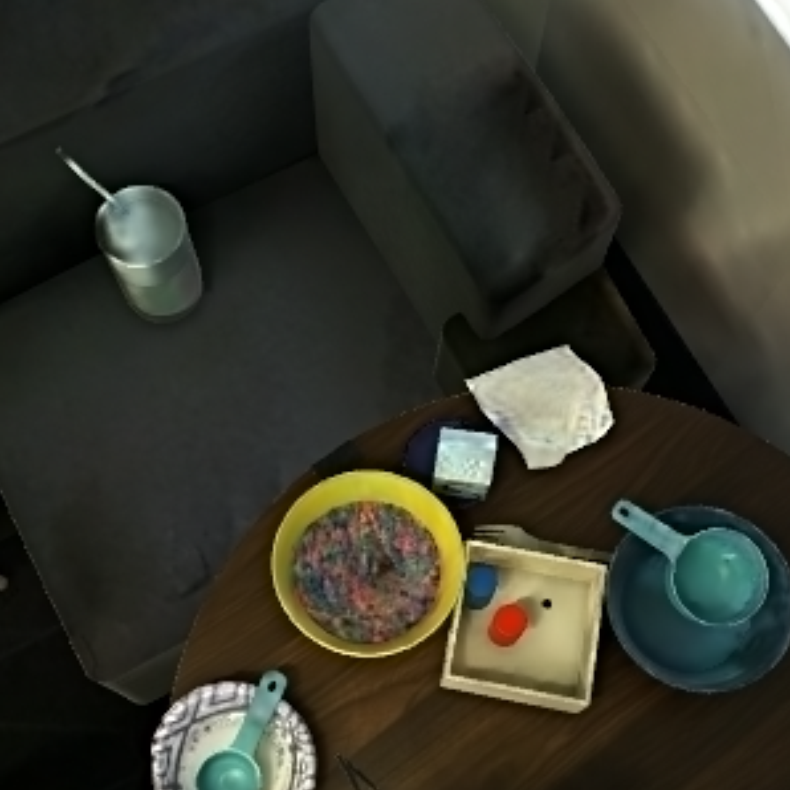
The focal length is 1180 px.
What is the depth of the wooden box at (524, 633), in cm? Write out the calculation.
True size ≈ 13.9 cm
Edge pixels: (513, 699), (540, 551)
Size in the image = √((540 − 513)² + (699 − 551)²) = 150 px
Distance = focal length × true size ÷ size in the image = 1180 × 13.9 ÷ 150 = 109.3 cm
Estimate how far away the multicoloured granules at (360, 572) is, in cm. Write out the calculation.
True size ≈ 14.0 cm
Edge pixels: (291, 572), (439, 572)
Size in the image = 439 − 291 = 148 px
Distance = focal length × true size ÷ size in the image = 1180 × 14.0 ÷ 148 = 111.6 cm
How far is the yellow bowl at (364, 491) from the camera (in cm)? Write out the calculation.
True size ≈ 17.6 cm
Edge pixels: (273, 563), (463, 563)
Size in the image = 463 − 273 = 190 px
Distance = focal length × true size ÷ size in the image = 1180 × 17.6 ÷ 190 = 109.3 cm
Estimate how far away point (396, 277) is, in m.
2.01
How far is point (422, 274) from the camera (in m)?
1.87
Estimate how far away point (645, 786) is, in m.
1.09
